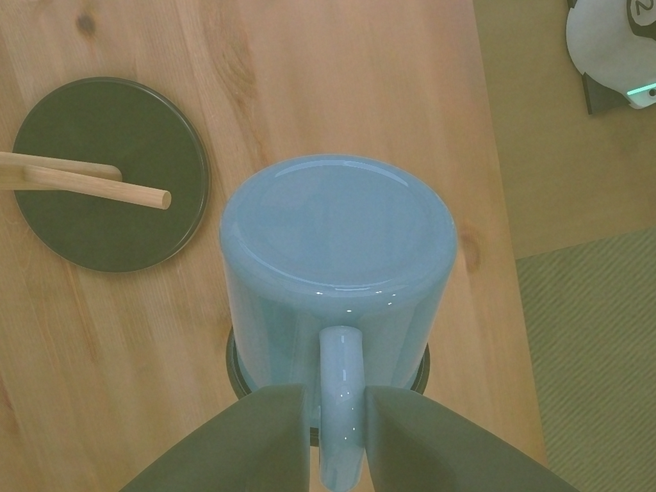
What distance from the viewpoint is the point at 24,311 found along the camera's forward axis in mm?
388

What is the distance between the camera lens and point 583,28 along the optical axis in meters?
0.49

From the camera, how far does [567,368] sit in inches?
47.37

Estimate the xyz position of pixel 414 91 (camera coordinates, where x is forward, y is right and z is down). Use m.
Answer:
(0.371, 0.071, -0.128)

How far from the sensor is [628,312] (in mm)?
1185

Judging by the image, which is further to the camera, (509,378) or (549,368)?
(549,368)

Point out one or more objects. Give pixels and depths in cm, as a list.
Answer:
- mug tree (82, 143): 35.3 cm
- blue mug (341, 259): 13.4 cm

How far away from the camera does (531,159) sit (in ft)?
1.78

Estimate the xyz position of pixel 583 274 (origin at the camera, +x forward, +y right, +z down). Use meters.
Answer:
(1.166, 0.665, 0.074)

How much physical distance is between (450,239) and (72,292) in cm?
35.9

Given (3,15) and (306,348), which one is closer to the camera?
(306,348)

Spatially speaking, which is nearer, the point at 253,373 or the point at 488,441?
the point at 488,441

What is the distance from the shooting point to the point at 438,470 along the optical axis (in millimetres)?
70

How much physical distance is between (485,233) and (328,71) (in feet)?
0.63

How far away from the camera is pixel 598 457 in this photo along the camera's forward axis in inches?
49.01

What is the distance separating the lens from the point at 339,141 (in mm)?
375

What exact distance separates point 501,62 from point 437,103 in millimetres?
215

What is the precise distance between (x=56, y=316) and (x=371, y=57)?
34.7 centimetres
